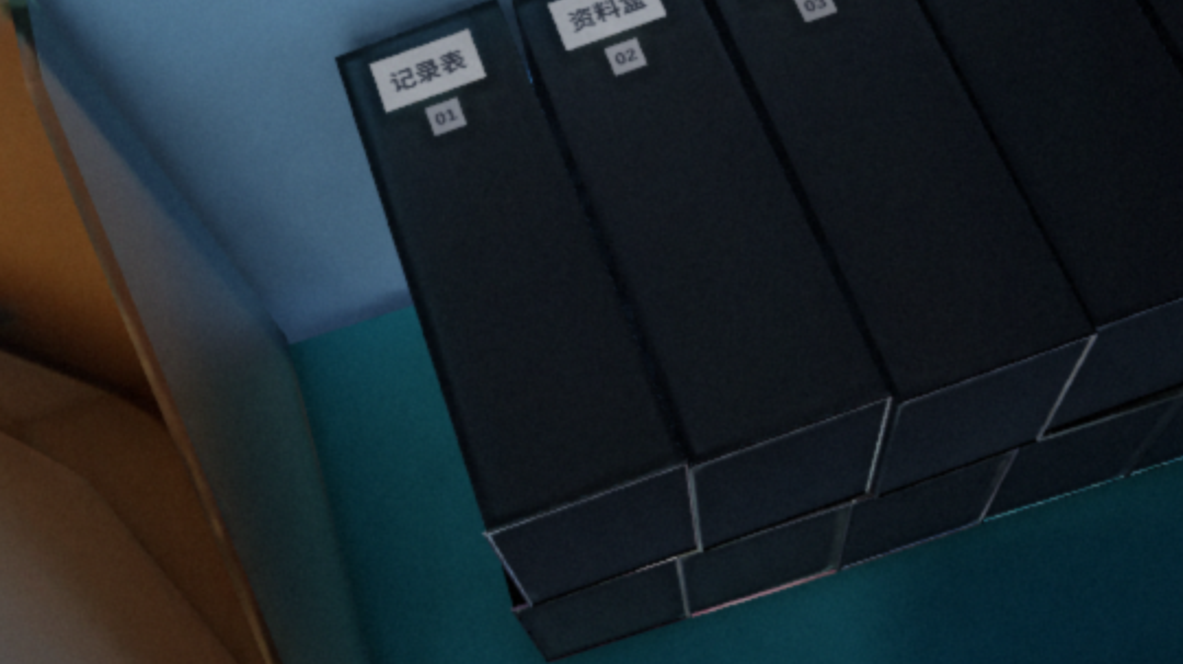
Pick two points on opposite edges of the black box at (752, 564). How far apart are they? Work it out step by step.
Physical size: about 6.5 cm
Endpoints: (683, 587), (847, 534)
Size in pixels = sqrt((847 - 683)^2 + (587 - 534)^2) = 172 px
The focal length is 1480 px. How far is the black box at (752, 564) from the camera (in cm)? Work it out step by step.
Depth = focal length * physical size / size in pixels = 1480 * 6.5 / 172 = 55.9 cm
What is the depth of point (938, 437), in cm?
47.5
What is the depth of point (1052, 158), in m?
0.45
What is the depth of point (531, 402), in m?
0.44
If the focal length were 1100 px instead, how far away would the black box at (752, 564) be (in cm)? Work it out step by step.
Depth = focal length * physical size / size in pixels = 1100 * 6.5 / 172 = 41.6 cm
